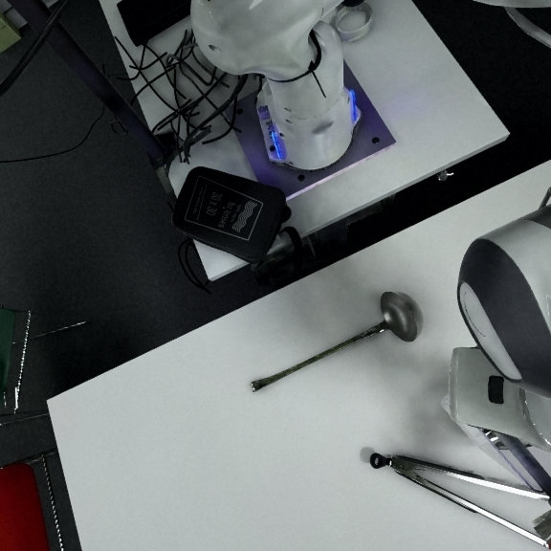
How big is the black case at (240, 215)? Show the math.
True span ≈ 20.7 cm
Edge pixels: (180, 191), (279, 232)
Span in pixels = √((279 − 180)² + (232 − 191)²) = 107 px
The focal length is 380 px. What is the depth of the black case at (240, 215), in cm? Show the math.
Distance from the camera = focal length × true span ÷ span in pixels = 380 × 20.7 ÷ 107 = 73.5 cm
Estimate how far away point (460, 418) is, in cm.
31.8
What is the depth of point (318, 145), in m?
0.67
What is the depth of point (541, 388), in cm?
23.2
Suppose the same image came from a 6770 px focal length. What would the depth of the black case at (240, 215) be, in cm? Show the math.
Distance from the camera = focal length × true span ÷ span in pixels = 6770 × 20.7 ÷ 107 = 1309.7 cm
